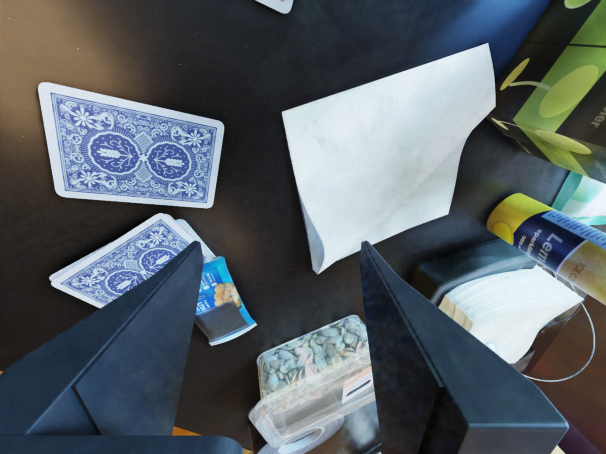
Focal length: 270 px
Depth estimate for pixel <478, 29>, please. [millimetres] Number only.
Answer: 195
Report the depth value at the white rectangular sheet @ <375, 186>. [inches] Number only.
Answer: 9.0
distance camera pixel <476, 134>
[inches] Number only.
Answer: 10.0
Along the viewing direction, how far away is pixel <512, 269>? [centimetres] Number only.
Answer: 39.2
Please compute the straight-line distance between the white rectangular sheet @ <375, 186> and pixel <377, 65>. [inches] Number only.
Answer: 3.5
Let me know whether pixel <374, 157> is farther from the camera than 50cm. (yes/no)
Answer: no
